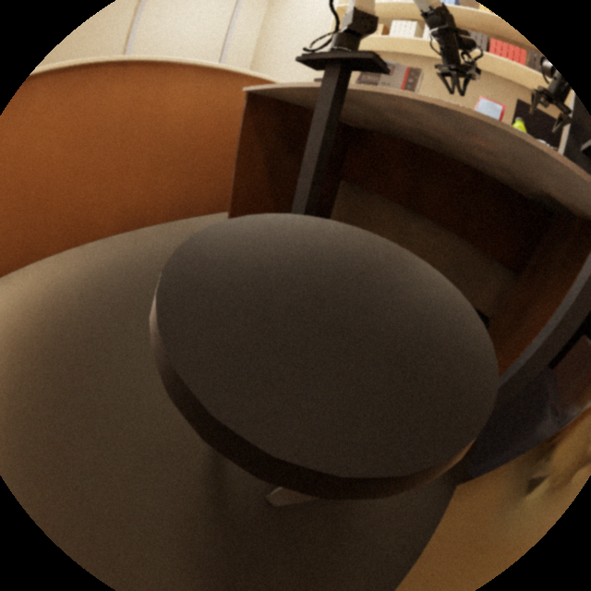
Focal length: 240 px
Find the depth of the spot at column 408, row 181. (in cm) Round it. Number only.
120
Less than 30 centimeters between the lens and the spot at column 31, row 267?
no
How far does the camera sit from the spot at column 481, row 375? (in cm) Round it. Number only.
13
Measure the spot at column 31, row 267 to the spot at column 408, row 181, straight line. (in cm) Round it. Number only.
210
